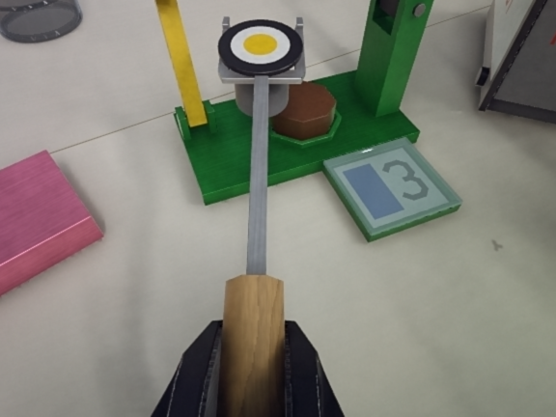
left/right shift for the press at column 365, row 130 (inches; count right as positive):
+3
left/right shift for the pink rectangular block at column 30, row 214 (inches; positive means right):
-5
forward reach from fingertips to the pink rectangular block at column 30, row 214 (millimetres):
92
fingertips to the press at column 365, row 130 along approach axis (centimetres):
17
